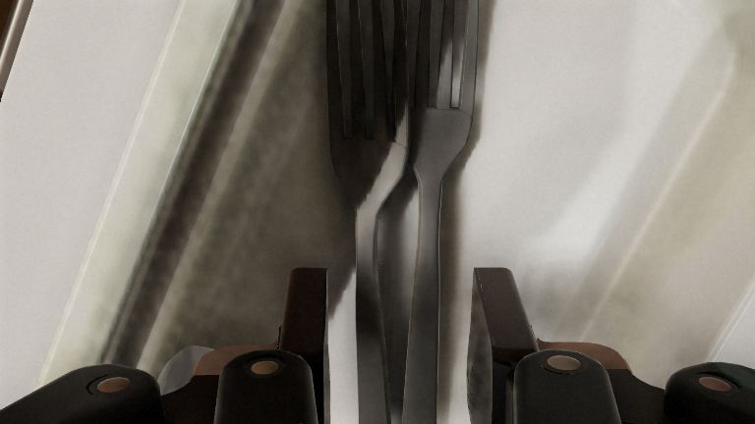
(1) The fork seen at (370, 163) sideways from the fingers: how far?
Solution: Compared with the fingertips, the fork seen at (370, 163) sits off to the side by 0.7 cm to the left.
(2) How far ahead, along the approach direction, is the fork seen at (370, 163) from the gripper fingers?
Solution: Depth-wise, along the approach, the fork seen at (370, 163) lies in front of the fingers by 0.8 cm.
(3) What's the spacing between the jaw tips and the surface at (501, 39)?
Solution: From the fingertips, the distance to the surface at (501, 39) comes to 5.2 cm.
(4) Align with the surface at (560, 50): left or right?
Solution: Aligning the TCP with the surface at (560, 50) requires a shift to the right.
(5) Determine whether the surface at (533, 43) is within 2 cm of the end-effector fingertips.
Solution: Nope.
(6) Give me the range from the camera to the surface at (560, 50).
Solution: From the viewpoint of this photo, the surface at (560, 50) is 16.1 cm away.
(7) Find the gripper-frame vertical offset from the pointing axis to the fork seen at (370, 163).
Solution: For the arm to point straight at the fork seen at (370, 163), its up/down shift in the gripper's own frame is 2.6 cm up.
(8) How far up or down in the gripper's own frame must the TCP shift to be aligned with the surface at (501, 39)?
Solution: The up/down offset of the surface at (501, 39) from the tool axis, in the end effector's frame, is 4.8 cm up.
